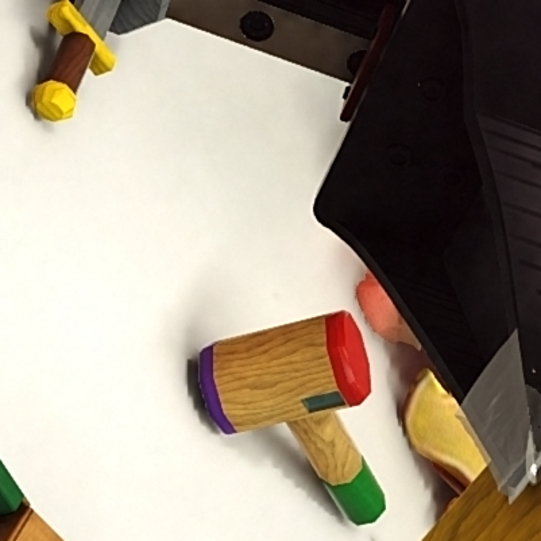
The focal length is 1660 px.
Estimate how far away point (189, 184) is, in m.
0.841
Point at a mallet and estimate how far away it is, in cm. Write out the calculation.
Pixel: (232, 374)
Edge pixels: (202, 394), (366, 353)
Size in pixels = √((366 − 202)² + (394 − 353)²) = 169 px
True size ≈ 7.8 cm
Distance from the camera = focal length × true size / size in pixels = 1660 × 7.8 / 169 = 76.6 cm
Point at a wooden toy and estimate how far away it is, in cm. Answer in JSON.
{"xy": [321, 451], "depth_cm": 79.8}
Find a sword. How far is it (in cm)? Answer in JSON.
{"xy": [95, 15], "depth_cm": 75.8}
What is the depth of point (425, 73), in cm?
27.7
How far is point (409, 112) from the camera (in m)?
0.284
